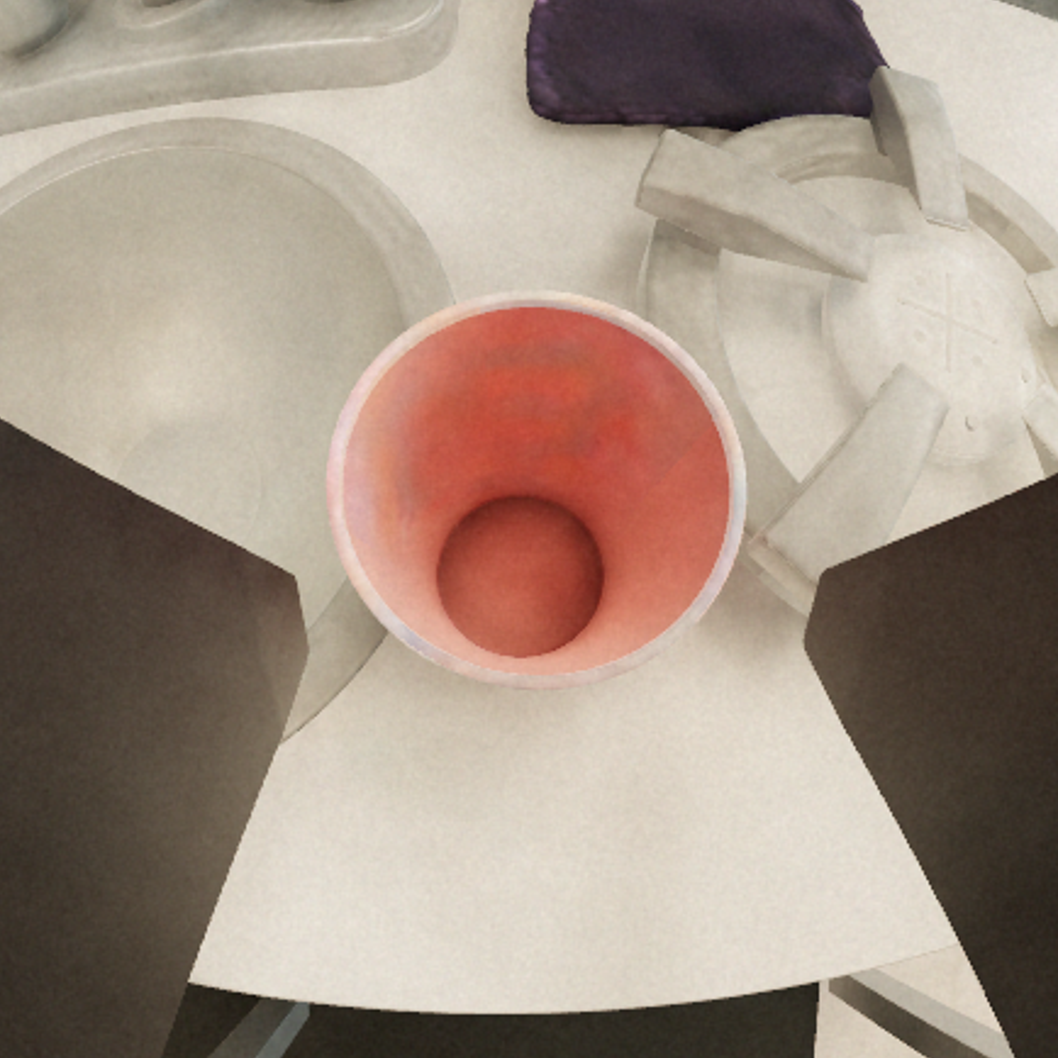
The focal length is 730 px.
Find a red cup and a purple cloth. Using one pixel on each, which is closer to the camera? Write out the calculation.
Red cup: at (564, 447), depth: about 10.7 cm
Purple cloth: at (652, 42), depth: about 16.4 cm
Compare the depths: 10.7 < 16.4
Closer to the camera: red cup
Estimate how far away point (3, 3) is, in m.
0.142
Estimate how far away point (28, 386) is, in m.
0.177
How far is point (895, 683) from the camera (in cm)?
6.0
